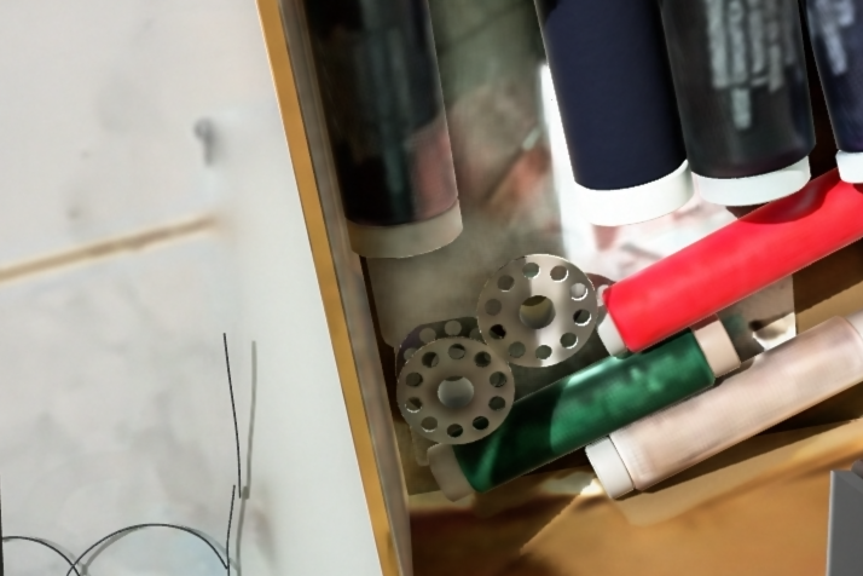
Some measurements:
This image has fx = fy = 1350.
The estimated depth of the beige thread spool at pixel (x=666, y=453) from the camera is 9 in.
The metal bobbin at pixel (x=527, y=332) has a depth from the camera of 9 in.
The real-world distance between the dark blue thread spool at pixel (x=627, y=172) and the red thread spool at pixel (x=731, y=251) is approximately 1 in.
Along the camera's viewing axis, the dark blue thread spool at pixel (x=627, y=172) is 8 in out.
